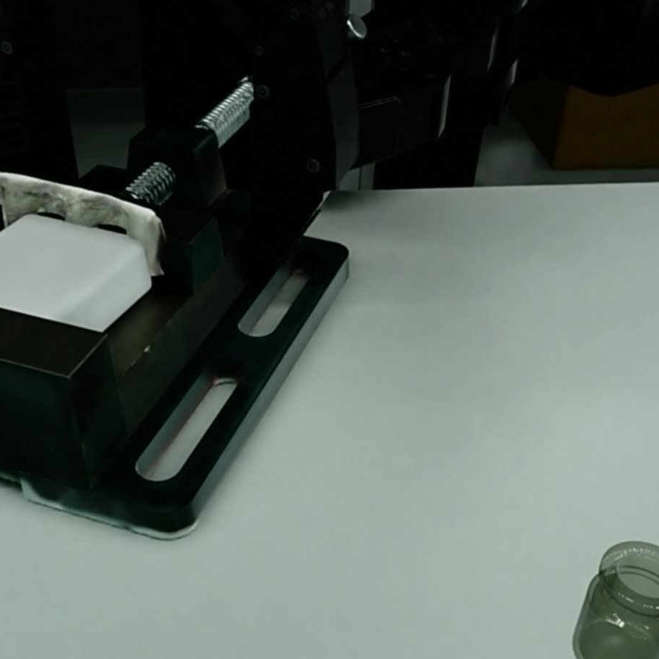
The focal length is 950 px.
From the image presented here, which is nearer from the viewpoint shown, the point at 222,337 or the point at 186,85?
the point at 222,337

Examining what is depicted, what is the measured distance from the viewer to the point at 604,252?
1.264 feet

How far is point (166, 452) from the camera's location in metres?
0.277

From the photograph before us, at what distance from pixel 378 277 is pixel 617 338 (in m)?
0.089

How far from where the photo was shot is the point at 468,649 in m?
0.226

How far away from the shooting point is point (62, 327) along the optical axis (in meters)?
0.248

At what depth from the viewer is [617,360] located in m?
0.325

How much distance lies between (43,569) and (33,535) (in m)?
0.013

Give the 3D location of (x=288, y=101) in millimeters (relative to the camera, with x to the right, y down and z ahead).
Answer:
(-13, -70, 294)

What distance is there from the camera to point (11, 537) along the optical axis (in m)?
0.247

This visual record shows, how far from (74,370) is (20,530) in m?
0.050

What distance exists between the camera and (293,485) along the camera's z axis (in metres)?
0.269

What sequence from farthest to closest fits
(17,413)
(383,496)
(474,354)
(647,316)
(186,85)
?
(186,85) → (647,316) → (474,354) → (383,496) → (17,413)

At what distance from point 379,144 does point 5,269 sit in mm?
173

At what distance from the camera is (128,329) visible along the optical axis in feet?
0.926

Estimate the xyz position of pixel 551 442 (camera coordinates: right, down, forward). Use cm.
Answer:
(6.7, 3.4, 28.9)

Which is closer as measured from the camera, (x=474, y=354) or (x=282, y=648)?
(x=282, y=648)
